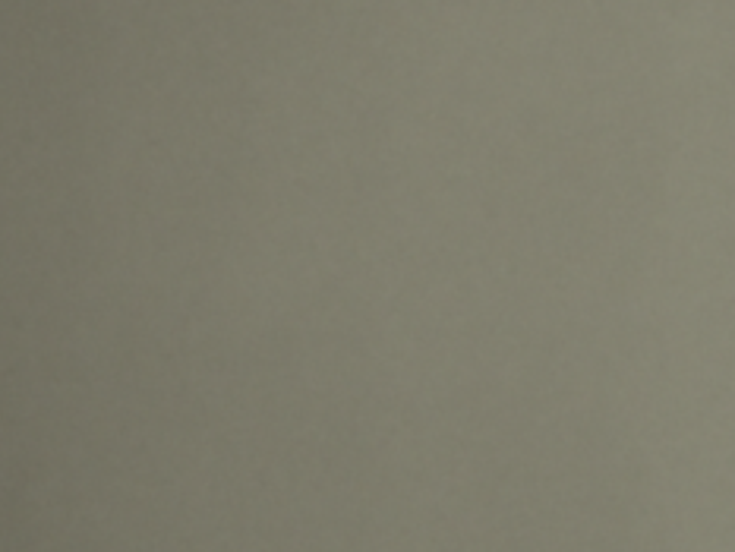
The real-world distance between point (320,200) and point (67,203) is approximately 2.3 centimeters.
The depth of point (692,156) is 59.3 centimeters.
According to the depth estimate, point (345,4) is 56.1 centimeters from the camera.
